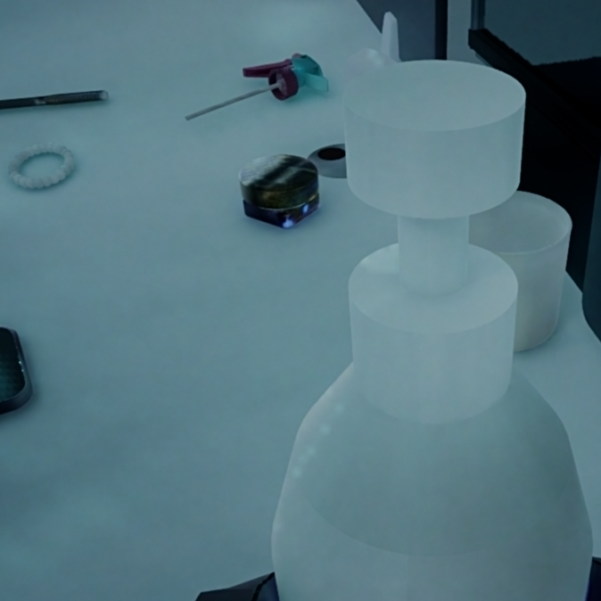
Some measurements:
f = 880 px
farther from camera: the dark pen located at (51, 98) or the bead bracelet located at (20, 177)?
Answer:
The dark pen
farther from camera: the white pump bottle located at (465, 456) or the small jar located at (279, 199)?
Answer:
The small jar
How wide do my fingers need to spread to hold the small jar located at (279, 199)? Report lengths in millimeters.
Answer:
61 millimeters
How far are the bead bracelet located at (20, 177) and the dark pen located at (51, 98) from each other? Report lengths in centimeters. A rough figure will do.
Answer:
17 centimeters
